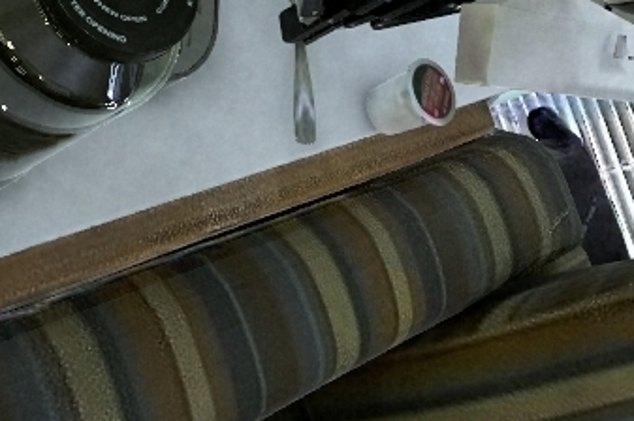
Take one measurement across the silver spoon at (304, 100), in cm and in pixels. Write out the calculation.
Real size ≈ 6.6 cm
Edge pixels: (304, 43), (304, 144)
Apparent size = 144 - 43 = 101 px
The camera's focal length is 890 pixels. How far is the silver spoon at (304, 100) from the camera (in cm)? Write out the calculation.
Distance = focal length · real size / apparent size = 890 · 6.6 / 101 = 58.2 cm
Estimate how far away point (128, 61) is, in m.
0.32
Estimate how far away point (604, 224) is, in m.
1.16
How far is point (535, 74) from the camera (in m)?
0.41
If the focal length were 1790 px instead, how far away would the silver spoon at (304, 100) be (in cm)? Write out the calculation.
Distance = focal length · real size / apparent size = 1790 · 6.6 / 101 = 117.0 cm
